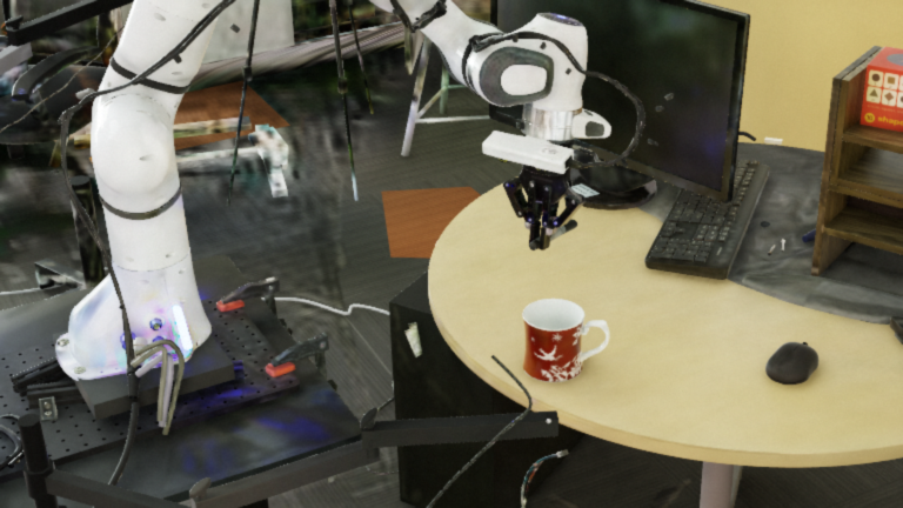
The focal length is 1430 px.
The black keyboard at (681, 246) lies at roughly 2.44 m from the camera.
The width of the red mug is 0.12 m.
